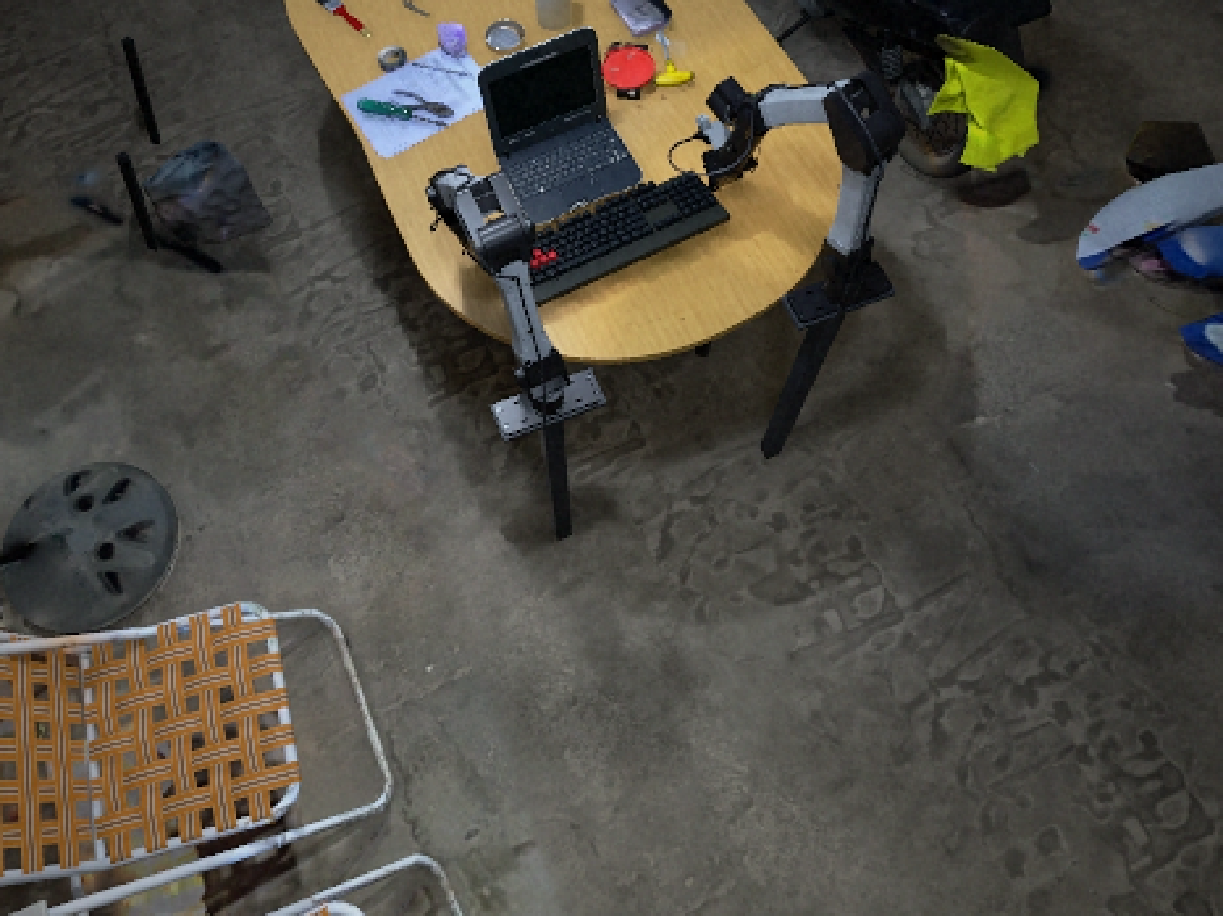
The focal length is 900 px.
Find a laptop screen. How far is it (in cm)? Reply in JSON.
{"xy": [568, 45], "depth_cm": 181.4}
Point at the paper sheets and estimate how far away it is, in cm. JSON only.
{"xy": [463, 87], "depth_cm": 204.7}
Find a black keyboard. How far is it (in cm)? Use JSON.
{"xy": [599, 245], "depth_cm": 180.3}
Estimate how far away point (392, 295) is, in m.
2.749
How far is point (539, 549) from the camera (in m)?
2.427
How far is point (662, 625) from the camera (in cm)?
233.3
